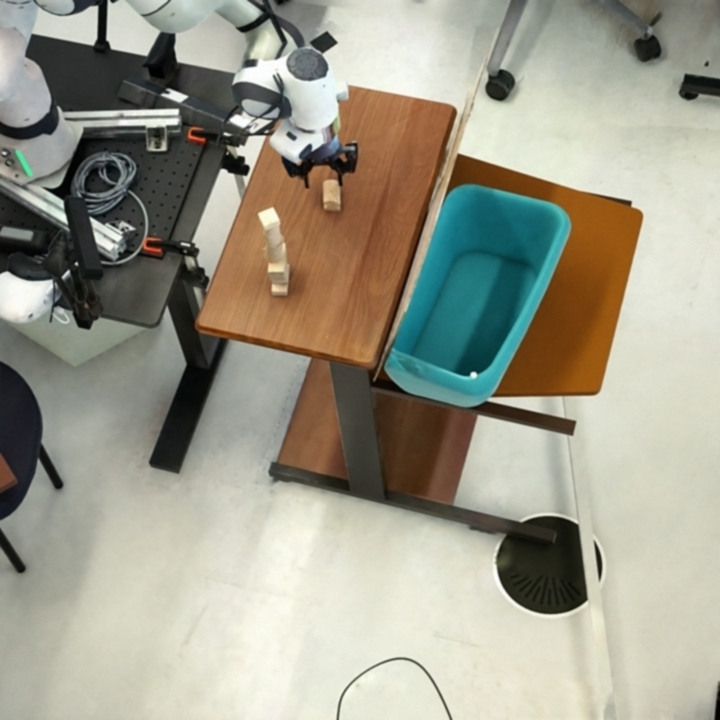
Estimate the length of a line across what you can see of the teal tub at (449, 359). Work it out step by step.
Real span ≈ 41.9 cm
Opposite edges: (440, 401), (514, 194)
Span in pixels = sqrt((514 - 440)^2 + (401 - 194)^2) = 220 px
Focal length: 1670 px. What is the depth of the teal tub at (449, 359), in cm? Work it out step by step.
Depth = focal length * real span / span in pixels = 1670 * 41.9 / 220 = 318.1 cm
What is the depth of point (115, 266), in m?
3.204
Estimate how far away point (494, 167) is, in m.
3.369
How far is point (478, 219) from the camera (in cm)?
320.4
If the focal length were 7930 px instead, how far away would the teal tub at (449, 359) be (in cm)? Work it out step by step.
Depth = focal length * real span / span in pixels = 7930 * 41.9 / 220 = 1510.3 cm
